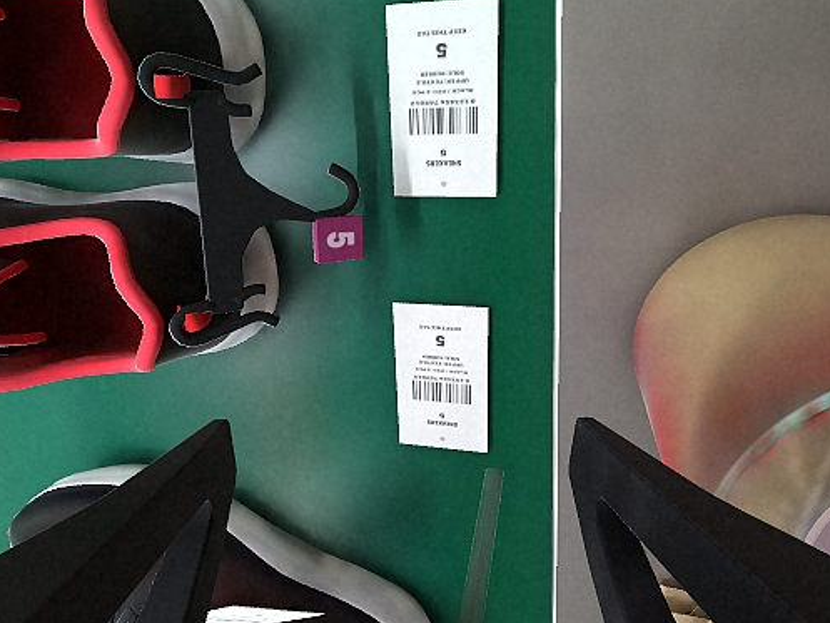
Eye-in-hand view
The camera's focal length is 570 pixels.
Would the gripper still be short of the white barcode tag at (x=448, y=411) after advancing 30 centimetres in the direction it points? (Y/N)
Answer:
N.
How far in front of the tool tip does the spot at pixel (x=308, y=366) sit along the gripper's pointing direction, ignoring sideways offset? A rough figure will do.
Answer:
17 centimetres.
sideways move needed to align with the spot at pixel (x=308, y=366)? A rough figure will do.
Answer:
5 centimetres left.
